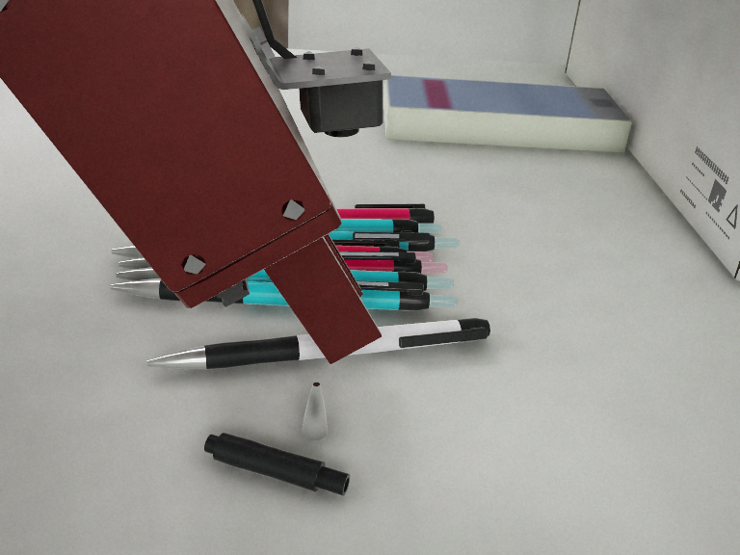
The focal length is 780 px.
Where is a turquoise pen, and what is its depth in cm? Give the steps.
Pixel: (383, 294)
Endpoints: (406, 311), (407, 283)
Span in the image = sqrt((407 - 406)**2 + (311 - 283)**2) = 28 px
Physical span ~ 1.2 cm
Distance = focal length * physical span / span in the image = 780 * 1.2 / 28 = 33.4 cm
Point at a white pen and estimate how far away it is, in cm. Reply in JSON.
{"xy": [435, 330], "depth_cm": 31.0}
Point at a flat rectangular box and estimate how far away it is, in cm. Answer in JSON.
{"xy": [441, 115], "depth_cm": 49.3}
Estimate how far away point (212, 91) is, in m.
0.161
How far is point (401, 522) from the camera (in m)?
0.238
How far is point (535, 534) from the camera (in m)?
0.238
